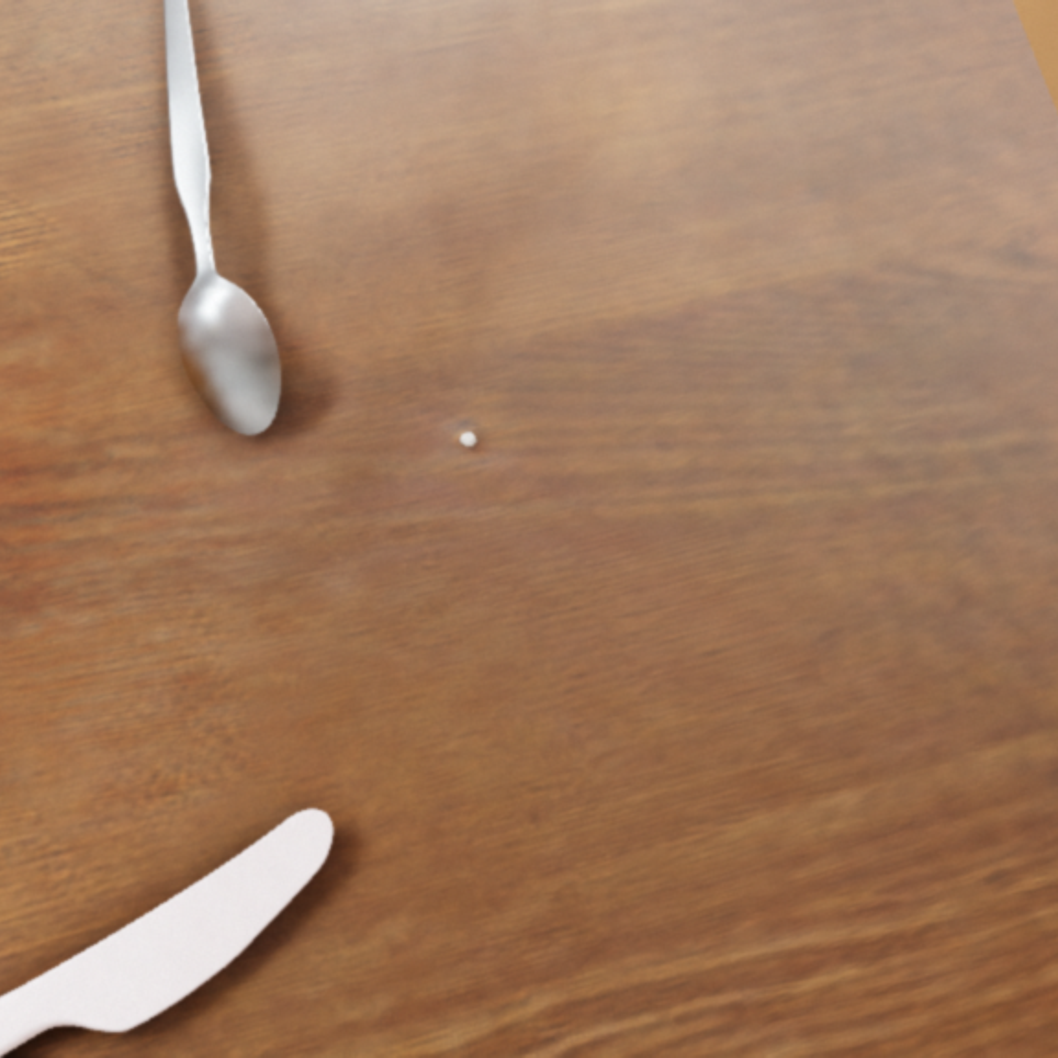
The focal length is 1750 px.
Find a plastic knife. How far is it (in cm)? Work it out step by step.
Position in the image: (201, 919)
Opposite edges: (104, 940), (150, 1019)
Size in the image = √((150 − 104)² + (1019 − 940)²) = 91 px
True size ≈ 2.2 cm
Depth = focal length × true size / size in the image = 1750 × 2.2 / 91 = 42.3 cm
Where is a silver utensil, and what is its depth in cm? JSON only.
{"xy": [237, 366], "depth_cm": 46.2}
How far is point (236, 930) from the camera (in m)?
0.431
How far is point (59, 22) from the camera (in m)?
0.498
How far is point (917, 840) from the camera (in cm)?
46.4
